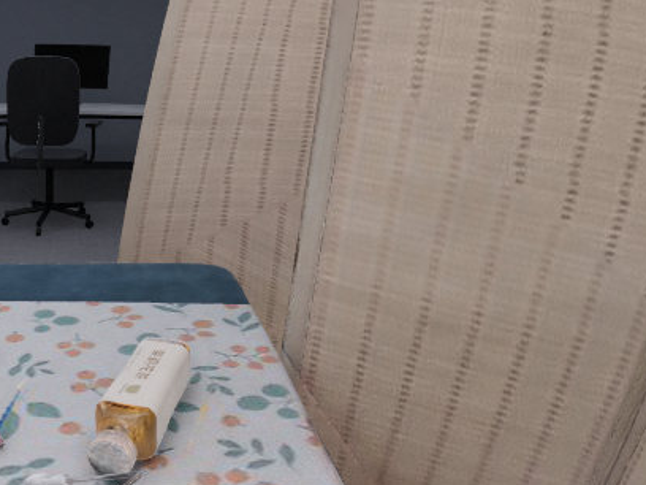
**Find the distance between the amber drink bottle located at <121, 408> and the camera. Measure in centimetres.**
47.2 cm

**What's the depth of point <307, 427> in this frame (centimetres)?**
57.7 cm

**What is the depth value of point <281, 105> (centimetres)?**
113.0 cm

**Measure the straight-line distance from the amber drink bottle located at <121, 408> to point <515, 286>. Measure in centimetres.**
44.8 cm

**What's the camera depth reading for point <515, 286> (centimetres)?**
65.5 cm

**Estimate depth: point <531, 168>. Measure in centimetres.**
62.4 cm

